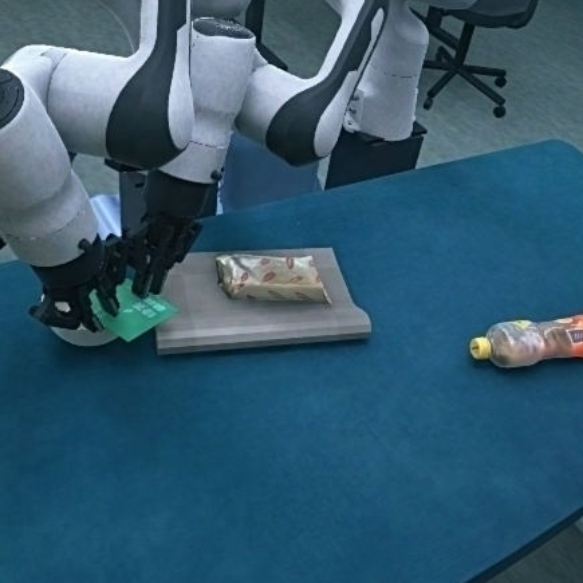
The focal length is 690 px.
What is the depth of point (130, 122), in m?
0.60
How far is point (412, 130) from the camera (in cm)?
152.5
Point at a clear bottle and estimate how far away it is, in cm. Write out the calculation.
Position in the image: (536, 343)
Opposite edges: (544, 321), (548, 358)
Size in pixels = √((548 − 544)² + (358 − 321)²) = 37 px
Real size ≈ 5.5 cm
Depth = focal length × real size ÷ size in pixels = 690 × 5.5 ÷ 37 = 102.6 cm
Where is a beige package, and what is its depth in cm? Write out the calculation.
Position in the image: (308, 284)
Opposite edges: (217, 275), (320, 280)
Size in pixels = √((320 − 217)² + (280 − 275)²) = 103 px
Real size ≈ 15.6 cm
Depth = focal length × real size ÷ size in pixels = 690 × 15.6 ÷ 103 = 104.5 cm
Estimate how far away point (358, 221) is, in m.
1.24
